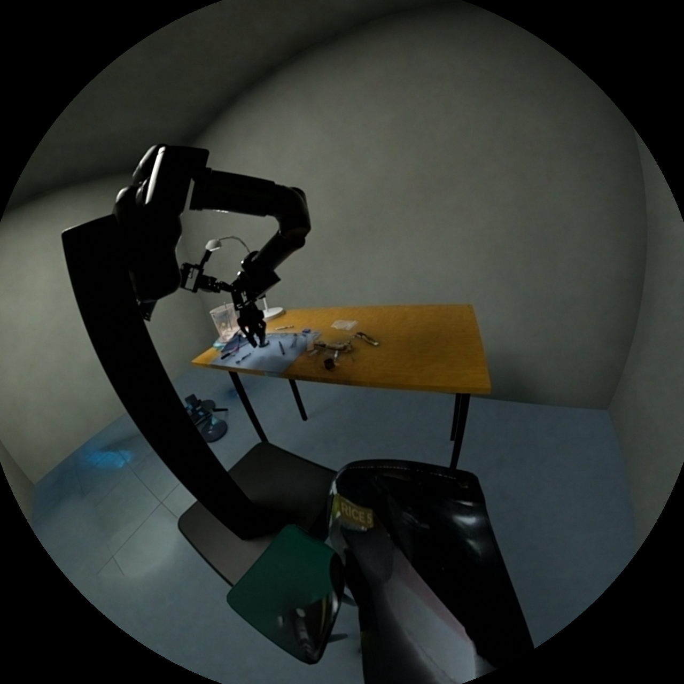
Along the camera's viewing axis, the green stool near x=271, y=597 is 36.7 cm out.
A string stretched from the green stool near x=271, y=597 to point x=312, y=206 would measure 198.2 cm.
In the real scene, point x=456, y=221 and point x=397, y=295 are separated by 60.0 cm, point to point.
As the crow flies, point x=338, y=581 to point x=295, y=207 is 87.6 cm.
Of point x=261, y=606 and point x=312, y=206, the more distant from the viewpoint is point x=312, y=206.
